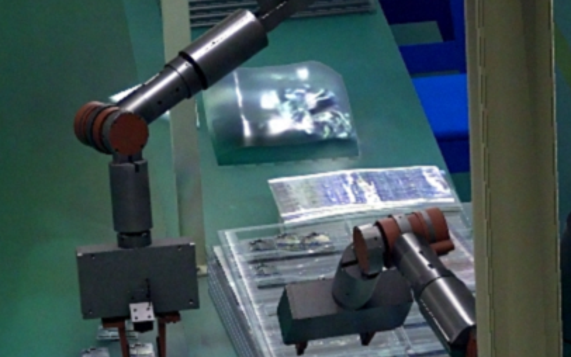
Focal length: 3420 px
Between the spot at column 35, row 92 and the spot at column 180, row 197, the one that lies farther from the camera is the spot at column 35, row 92.
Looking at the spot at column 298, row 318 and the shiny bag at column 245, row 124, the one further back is the shiny bag at column 245, row 124.
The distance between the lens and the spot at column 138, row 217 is 4.14 metres.
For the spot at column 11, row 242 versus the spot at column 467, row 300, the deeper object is the spot at column 11, row 242.
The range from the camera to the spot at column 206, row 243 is 4.60 metres.
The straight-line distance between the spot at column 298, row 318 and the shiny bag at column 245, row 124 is 1.01 metres.
